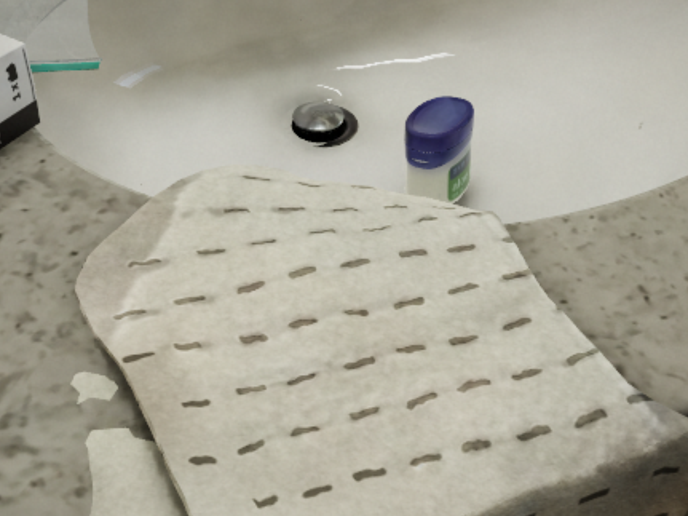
Question: closest to cam between the basin drain stopper at column 313, row 125 and the blue white container at column 427, row 131? Use a full sentence.
Answer: For the basin drain stopper at column 313, row 125 versus the blue white container at column 427, row 131, closer to the camera is the blue white container.

Question: What's the range from the camera to the spot at column 441, row 2 in millimeters? Use a full sentence.
Answer: The camera is separated from the spot at column 441, row 2 by 736 mm.

Question: Depth to the spot at column 85, row 142, please. Give it in millimeters. Use a full sentence.
Answer: From where the picture was taken, the spot at column 85, row 142 is about 590 mm away.

Question: If you stretched a string from the blue white container at column 427, row 131 straight to the spot at column 219, row 80, how long would it be in millimeters? Use a full sentence.
Answer: The blue white container at column 427, row 131 and the spot at column 219, row 80 sit about 194 mm from each other.

Question: Can you tell if the spot at column 219, row 80 is more than 2000 mm away from the camera? Reply YES or NO.
Answer: NO

Question: What's the difference between how far the spot at column 395, row 289 is and how far the spot at column 543, row 491 is from the camera in millimeters? Use a full sentence.
Answer: Along the viewing axis, the spot at column 395, row 289 lies beyond the spot at column 543, row 491 by 55 mm.

Question: Is the spot at column 184, row 42 more distant from the camera than 1000 mm? Reply YES or NO.
Answer: NO

